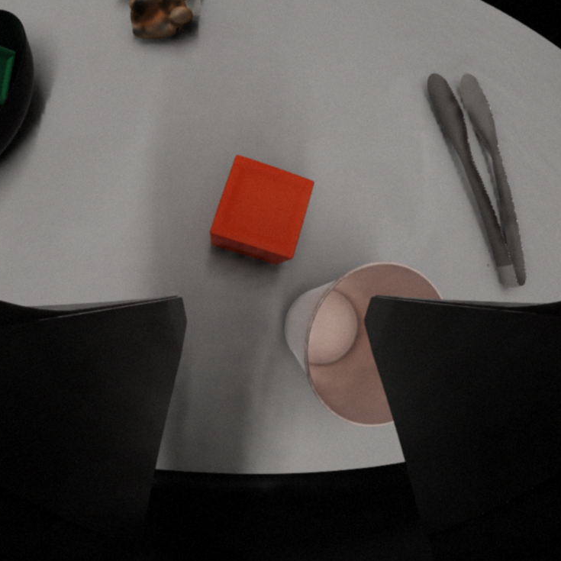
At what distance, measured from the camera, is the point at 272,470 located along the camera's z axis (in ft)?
0.867

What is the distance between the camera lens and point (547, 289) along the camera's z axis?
330 millimetres

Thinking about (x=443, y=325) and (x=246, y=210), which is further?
(x=246, y=210)

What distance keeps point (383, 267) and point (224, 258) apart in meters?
0.128

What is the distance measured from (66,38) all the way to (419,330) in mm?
382

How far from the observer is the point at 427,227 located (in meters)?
0.297

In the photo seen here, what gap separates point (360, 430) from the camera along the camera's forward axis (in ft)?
0.918

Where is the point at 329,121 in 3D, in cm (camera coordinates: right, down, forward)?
(4.5, -13.9, 28.2)

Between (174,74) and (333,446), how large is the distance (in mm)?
352

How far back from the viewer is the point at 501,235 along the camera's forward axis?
0.287 meters

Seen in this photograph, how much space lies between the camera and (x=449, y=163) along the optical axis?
305 mm

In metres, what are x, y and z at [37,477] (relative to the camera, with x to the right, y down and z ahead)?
(-0.028, 0.024, 0.029)

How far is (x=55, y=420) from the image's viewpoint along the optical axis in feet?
0.113

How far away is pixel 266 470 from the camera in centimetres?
26.4

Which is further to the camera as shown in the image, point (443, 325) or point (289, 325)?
point (289, 325)

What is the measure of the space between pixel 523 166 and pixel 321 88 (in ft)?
0.856

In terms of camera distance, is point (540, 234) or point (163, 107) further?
point (540, 234)

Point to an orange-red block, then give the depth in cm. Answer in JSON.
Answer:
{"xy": [249, 213], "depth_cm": 21.3}
